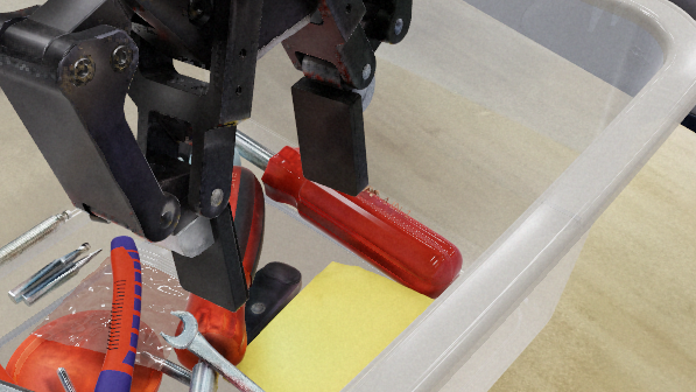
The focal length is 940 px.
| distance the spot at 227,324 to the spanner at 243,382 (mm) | 24 |
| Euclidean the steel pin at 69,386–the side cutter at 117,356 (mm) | 24 |
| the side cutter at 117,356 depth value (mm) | 359 |
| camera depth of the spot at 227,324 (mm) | 359 |
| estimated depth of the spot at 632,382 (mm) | 377 |
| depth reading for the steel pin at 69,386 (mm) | 364 |
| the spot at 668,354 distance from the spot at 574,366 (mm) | 41 |
